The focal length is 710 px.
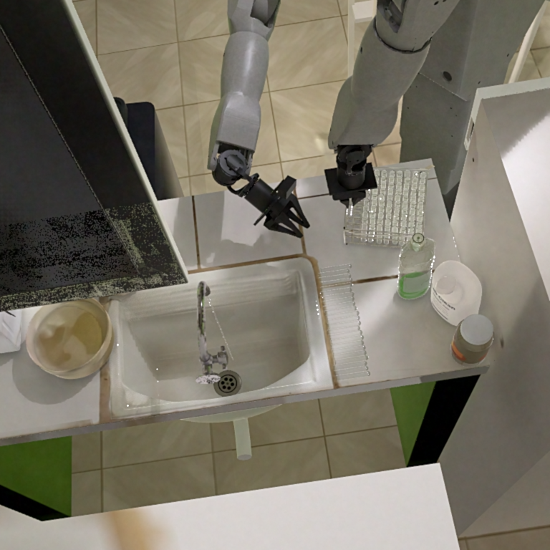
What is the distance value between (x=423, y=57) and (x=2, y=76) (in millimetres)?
695

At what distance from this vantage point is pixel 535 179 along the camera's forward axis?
120.6cm

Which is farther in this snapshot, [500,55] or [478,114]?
[500,55]

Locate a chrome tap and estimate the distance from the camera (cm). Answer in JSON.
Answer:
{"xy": [207, 374], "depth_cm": 134.8}

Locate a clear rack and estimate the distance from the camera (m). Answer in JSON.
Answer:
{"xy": [418, 218], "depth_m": 1.603}

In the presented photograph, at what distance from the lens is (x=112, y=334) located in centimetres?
158.0

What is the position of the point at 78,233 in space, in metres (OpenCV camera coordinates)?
(-0.239, -0.051, 0.864)

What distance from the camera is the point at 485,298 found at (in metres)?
1.472

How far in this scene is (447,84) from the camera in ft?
4.951

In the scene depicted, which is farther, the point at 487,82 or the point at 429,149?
the point at 429,149

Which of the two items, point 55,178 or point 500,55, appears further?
point 500,55

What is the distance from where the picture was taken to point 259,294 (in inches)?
65.67

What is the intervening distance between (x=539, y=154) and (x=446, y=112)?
48.6 cm

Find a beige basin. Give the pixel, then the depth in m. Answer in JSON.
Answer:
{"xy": [86, 346], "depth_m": 1.565}

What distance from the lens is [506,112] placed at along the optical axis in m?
1.276

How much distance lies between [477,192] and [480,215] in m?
0.047

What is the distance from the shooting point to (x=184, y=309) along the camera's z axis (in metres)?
1.674

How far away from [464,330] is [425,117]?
23.85 inches

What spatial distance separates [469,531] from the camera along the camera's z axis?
2.103 metres

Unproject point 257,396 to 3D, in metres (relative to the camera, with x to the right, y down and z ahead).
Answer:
(-0.038, 0.259, 1.521)
